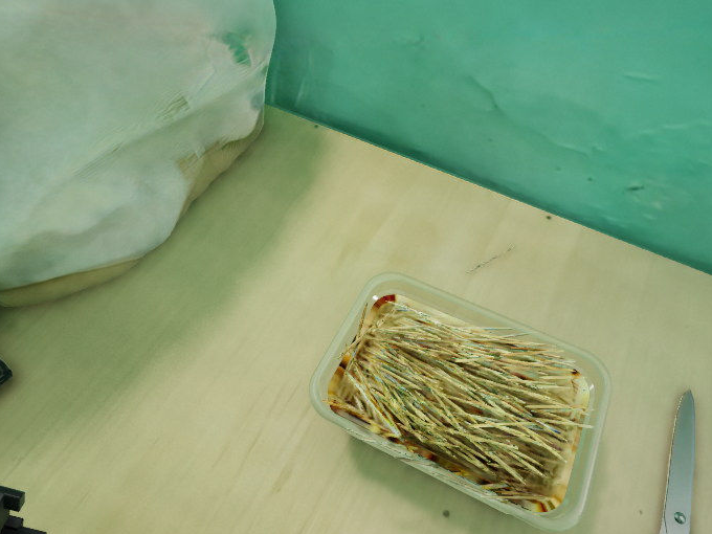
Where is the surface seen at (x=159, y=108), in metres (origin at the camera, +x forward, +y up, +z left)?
(0.380, 0.115, 0.142)

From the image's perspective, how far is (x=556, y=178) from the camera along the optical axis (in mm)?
481

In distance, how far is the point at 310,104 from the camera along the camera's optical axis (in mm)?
570

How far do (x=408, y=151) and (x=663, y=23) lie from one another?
0.843ft

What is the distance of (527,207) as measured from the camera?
51.4cm

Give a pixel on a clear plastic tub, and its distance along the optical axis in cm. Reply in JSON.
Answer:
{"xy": [318, 387], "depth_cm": 33.7}

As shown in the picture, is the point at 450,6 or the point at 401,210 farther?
the point at 401,210

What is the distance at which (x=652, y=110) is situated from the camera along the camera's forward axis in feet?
1.282

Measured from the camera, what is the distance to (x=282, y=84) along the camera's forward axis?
0.568 meters

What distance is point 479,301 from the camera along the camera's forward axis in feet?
1.490

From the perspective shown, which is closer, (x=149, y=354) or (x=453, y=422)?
(x=453, y=422)

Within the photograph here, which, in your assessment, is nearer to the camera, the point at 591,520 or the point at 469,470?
the point at 469,470

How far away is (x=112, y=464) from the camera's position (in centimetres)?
37.7

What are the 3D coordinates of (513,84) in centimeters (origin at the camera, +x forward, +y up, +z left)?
(43.2, 15.2, -13.1)

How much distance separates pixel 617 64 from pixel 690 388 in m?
0.257

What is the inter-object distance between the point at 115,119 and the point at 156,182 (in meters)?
0.113

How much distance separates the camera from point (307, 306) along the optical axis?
0.450m

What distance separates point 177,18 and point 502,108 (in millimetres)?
271

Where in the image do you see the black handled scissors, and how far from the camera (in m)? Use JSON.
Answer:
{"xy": [677, 463], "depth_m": 0.374}
